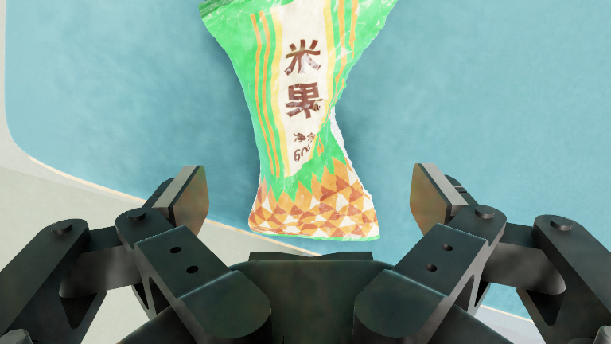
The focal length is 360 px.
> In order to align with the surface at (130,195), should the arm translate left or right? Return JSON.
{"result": "left"}
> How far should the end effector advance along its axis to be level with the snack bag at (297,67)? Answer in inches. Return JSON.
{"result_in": 1.7}
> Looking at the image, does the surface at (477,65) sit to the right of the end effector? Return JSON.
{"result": true}
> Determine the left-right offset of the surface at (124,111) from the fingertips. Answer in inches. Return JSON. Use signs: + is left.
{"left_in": 5.2}
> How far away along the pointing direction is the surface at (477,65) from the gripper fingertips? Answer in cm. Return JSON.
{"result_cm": 11.4}
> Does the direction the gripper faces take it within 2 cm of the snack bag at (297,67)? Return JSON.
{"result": false}
